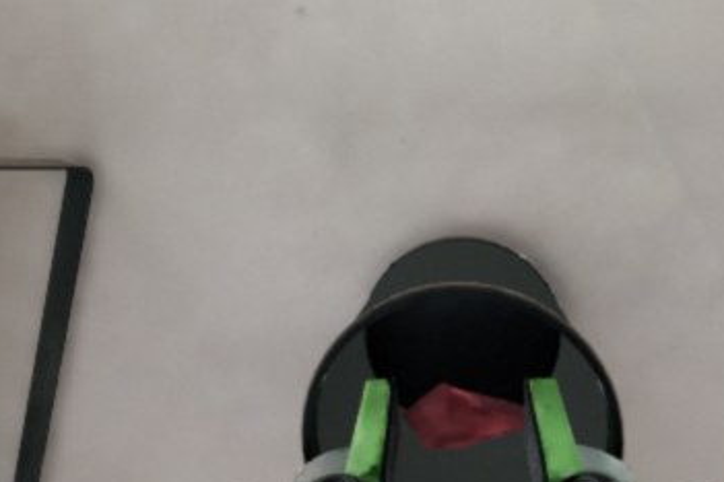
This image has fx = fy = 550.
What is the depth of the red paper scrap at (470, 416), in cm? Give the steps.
True size ≈ 3.5 cm
Edge pixels: (402, 416), (523, 416)
Size in pixels = 523 - 402 = 121 px
Distance from the camera = focal length × true size / size in pixels = 550 × 3.5 / 121 = 15.9 cm
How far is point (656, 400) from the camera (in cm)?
23.1
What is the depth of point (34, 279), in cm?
24.1
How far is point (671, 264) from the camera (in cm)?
22.1
